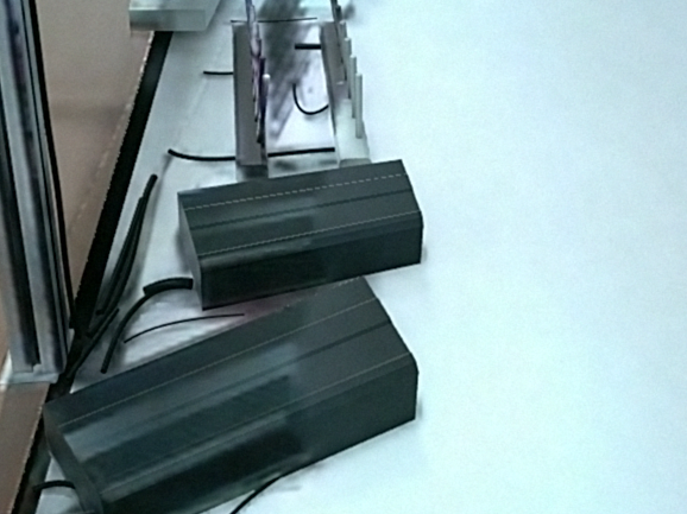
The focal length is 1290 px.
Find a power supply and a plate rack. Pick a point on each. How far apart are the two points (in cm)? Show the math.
Power supply: pixel (265, 219), depth ~ 120.5 cm
Plate rack: pixel (250, 125), depth ~ 139.5 cm
Gap in the image plane ~ 10.7 cm
Depth gap = 139.5 - 120.5 = 19.0 cm
Total distance = sqrt(gap in the image plane**2 + depth gap**2) = sqrt(10.7**2 + 19.0**2) = 21.8 cm
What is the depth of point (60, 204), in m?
1.044
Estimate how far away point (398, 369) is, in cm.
101.8
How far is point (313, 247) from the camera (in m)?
1.175
